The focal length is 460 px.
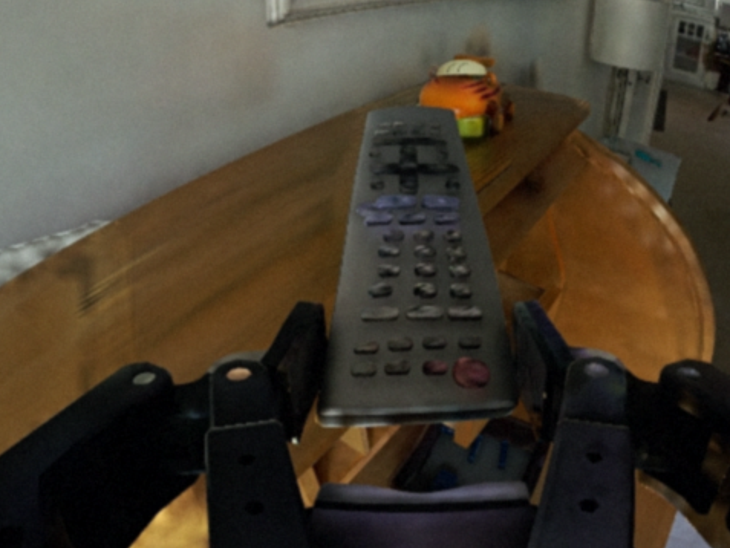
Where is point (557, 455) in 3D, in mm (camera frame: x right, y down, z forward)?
(25, 25, 53)

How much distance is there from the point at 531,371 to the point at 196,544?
20.4cm

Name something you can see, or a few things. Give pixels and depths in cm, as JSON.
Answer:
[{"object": "lamp", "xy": [629, 34], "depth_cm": 108.6}, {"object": "remote control", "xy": [453, 329], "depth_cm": 12.2}]

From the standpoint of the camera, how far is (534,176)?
0.426 metres

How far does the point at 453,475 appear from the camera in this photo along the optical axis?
569 millimetres

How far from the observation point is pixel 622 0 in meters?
1.040

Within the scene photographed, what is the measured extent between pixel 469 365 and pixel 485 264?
0.143 feet

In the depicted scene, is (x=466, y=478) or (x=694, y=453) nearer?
(x=694, y=453)

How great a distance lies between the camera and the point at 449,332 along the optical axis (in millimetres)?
122

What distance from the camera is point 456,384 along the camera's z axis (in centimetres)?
10.9

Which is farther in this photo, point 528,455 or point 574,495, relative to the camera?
point 528,455

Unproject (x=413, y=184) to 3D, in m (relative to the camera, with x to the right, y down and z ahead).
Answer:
(0.019, -0.035, 0.176)

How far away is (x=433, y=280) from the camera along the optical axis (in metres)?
0.137

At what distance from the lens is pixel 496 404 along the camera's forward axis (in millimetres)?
106

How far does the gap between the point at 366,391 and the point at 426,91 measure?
0.377 meters

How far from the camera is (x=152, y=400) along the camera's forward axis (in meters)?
0.077

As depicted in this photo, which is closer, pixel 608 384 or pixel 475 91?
pixel 608 384

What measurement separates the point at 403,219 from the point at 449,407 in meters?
0.075
